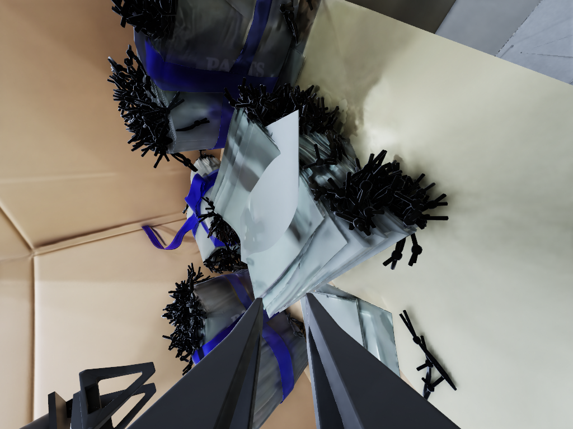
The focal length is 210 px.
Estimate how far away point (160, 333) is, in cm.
47.7
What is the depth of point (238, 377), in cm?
5.6
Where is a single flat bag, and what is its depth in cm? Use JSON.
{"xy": [279, 177], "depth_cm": 23.8}
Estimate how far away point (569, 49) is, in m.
0.43
